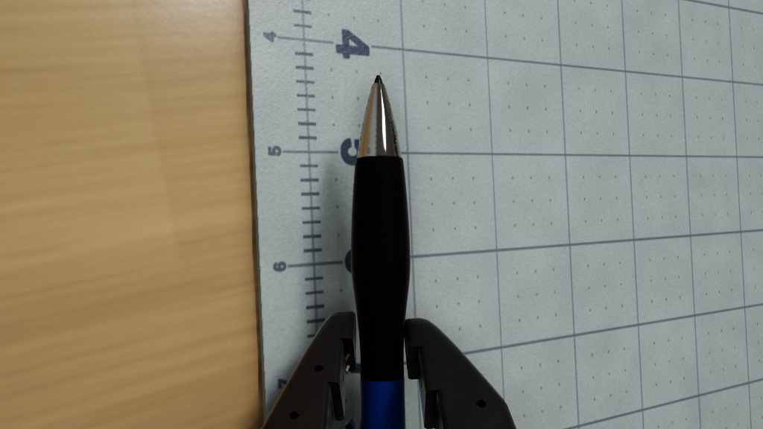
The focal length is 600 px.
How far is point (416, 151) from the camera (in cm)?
14.9
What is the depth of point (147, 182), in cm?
12.4
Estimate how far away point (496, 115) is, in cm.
16.0
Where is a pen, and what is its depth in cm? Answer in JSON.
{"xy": [375, 302], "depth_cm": 11.7}
